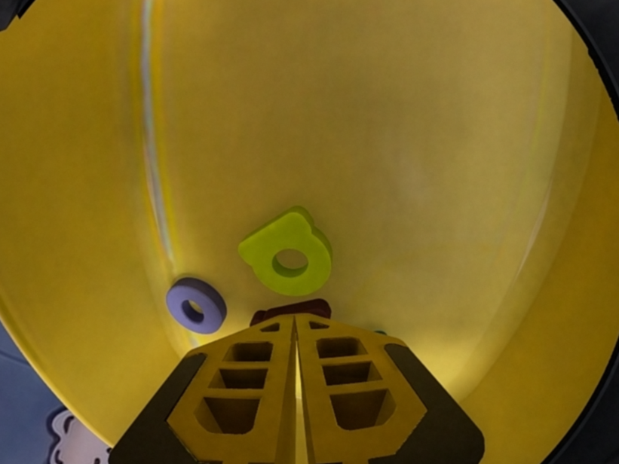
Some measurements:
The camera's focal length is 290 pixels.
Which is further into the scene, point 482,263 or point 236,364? point 482,263
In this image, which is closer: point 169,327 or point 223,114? point 223,114
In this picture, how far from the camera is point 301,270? 87 mm
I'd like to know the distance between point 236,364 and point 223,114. 63 mm
